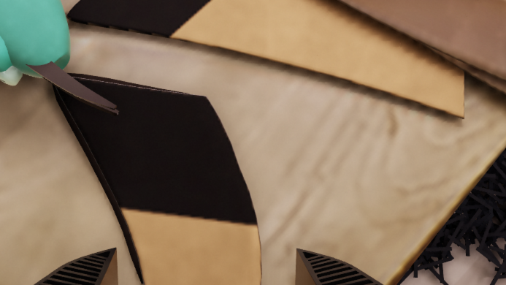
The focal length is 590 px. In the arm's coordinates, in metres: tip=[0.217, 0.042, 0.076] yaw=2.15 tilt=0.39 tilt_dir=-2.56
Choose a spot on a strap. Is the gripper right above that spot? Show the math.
Strap: pixel (468, 27)
Going straight down, the gripper lands at: (205, 272)
Gap right in the picture ~ 0.103 m
Gap up in the picture ~ 0.094 m
Picture right, in the arm's axes = (cos(yaw), sin(yaw)) = (cos(2.15), sin(2.15)) = (-0.547, 0.837)
Picture up, in the arm's axes = (-sin(yaw), cos(yaw)) = (-0.837, -0.547)
Move = gap right * picture right + gap up * picture up = 0.103 * (-0.547, 0.837) + 0.094 * (-0.837, -0.547) = (-0.135, 0.035) m
Goal = tip + move = (0.217, 0.042) + (-0.135, 0.035) = (0.082, 0.077) m
Distance to move = sqrt((-0.135)**2 + 0.035**2) = 0.139 m
Lined up (within 0.02 m)? 0.139 >= 0.02, so no
